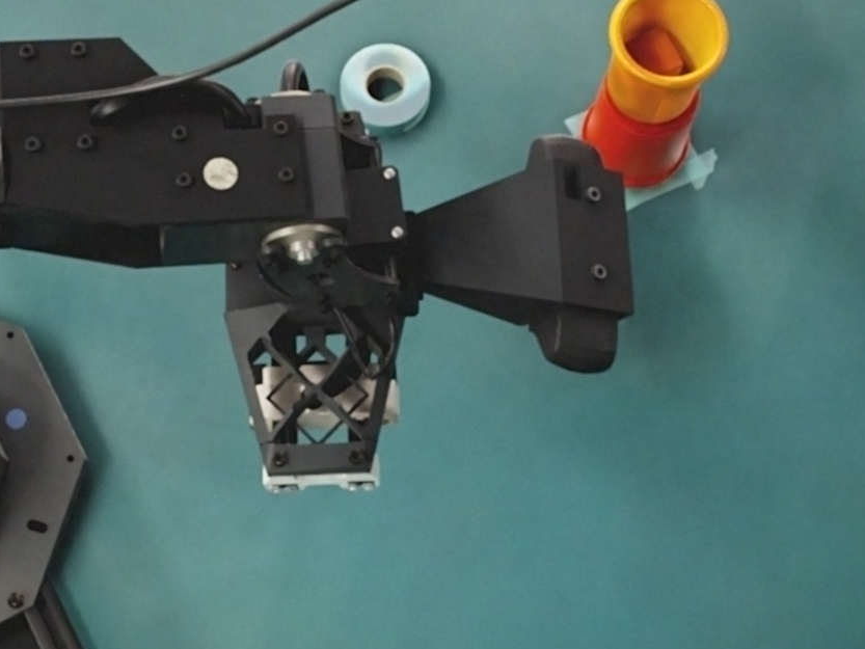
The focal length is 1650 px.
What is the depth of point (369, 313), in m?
0.622
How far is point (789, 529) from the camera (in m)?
0.897
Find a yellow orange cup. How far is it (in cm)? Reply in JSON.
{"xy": [693, 42], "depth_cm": 87.6}
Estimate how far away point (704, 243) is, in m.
0.947
